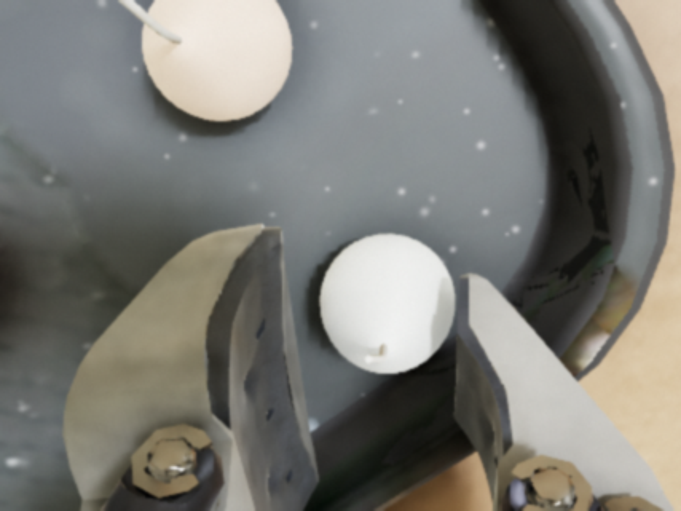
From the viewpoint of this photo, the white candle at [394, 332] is 0.111 m away.
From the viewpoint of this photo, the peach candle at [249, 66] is 0.113 m away.
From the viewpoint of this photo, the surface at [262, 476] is 0.111 m away.
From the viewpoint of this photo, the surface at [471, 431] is 0.115 m away.
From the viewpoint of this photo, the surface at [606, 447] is 0.091 m away.
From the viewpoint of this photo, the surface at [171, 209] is 0.145 m away.
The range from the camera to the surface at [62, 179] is 0.145 m.
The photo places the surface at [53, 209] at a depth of 0.147 m.
